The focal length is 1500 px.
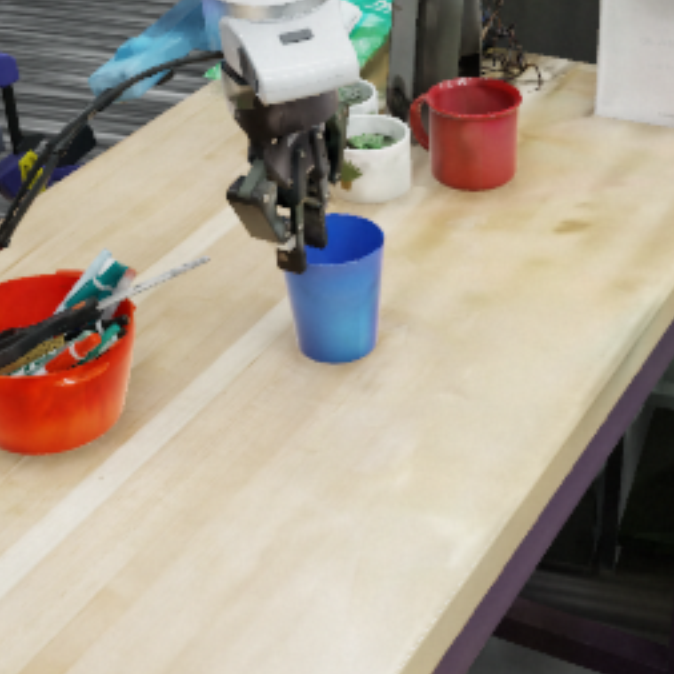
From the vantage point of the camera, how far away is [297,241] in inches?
42.10

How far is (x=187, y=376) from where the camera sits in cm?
115.5

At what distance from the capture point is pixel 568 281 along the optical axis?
1248 millimetres

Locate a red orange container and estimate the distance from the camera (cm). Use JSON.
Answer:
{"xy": [46, 408], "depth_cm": 103.8}

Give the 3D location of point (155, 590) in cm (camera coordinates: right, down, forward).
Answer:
(-11.5, 16.0, 95.5)

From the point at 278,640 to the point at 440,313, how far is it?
15.14 inches

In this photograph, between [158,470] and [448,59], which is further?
[448,59]

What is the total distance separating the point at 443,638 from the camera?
938mm

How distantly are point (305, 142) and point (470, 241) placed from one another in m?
0.310

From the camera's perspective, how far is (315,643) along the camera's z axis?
0.908 m

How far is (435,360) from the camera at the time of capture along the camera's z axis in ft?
3.798

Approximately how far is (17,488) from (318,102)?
0.339 m

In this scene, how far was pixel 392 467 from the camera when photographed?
3.441 feet

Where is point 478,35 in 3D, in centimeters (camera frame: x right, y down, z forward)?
(14.7, -31.4, 155.7)

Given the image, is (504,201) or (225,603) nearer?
(225,603)

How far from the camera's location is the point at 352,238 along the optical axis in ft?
3.842

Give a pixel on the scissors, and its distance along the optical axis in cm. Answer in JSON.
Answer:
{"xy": [19, 344], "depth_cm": 106.1}

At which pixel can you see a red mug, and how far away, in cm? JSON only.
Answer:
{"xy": [472, 129], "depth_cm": 134.8}

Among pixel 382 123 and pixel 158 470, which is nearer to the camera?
pixel 158 470

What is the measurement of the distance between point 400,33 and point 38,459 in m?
0.597
